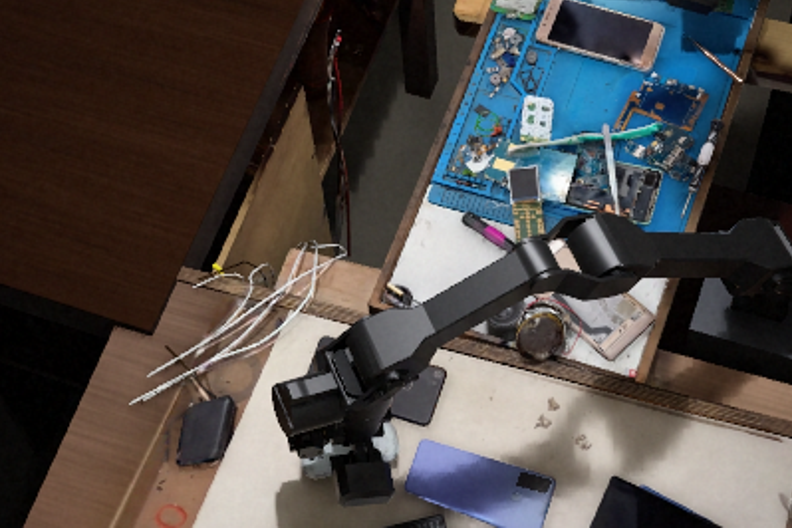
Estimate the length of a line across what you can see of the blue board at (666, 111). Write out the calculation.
True span ≈ 9.0 cm
Opposite edges: (629, 98), (696, 122)
Span in pixels = sqrt((696 - 629)^2 + (122 - 98)^2) = 71 px
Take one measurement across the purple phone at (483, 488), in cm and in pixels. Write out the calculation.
True span ≈ 16.4 cm
Opposite edges: (411, 464), (547, 510)
Span in pixels = sqrt((547 - 411)^2 + (510 - 464)^2) = 144 px
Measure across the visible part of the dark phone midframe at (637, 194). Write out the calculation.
True span ≈ 4.8 cm
Opposite edges: (617, 190), (656, 198)
Span in pixels = sqrt((656 - 617)^2 + (198 - 190)^2) = 40 px
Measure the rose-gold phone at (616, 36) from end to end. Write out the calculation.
True span ≈ 15.1 cm
Opposite edges: (544, 17), (656, 47)
Span in pixels = sqrt((656 - 544)^2 + (47 - 17)^2) = 116 px
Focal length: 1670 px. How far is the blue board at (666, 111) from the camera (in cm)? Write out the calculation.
Depth = focal length * true span / span in pixels = 1670 * 9.0 / 71 = 211.7 cm
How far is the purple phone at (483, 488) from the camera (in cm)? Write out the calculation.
Depth = focal length * true span / span in pixels = 1670 * 16.4 / 144 = 190.2 cm
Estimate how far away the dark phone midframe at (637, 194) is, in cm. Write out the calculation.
Depth = focal length * true span / span in pixels = 1670 * 4.8 / 40 = 200.4 cm
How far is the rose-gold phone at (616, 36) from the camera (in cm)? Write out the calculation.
Depth = focal length * true span / span in pixels = 1670 * 15.1 / 116 = 217.4 cm
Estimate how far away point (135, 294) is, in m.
2.09
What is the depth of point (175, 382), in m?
2.03
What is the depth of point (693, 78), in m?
2.14
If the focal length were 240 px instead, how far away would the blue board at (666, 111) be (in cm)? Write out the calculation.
Depth = focal length * true span / span in pixels = 240 * 9.0 / 71 = 30.4 cm
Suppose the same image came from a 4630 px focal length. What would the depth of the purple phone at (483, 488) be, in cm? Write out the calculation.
Depth = focal length * true span / span in pixels = 4630 * 16.4 / 144 = 527.3 cm
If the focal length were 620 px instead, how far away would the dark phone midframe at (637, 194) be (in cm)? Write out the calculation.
Depth = focal length * true span / span in pixels = 620 * 4.8 / 40 = 74.4 cm
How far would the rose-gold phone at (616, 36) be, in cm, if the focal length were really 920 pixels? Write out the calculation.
Depth = focal length * true span / span in pixels = 920 * 15.1 / 116 = 119.8 cm
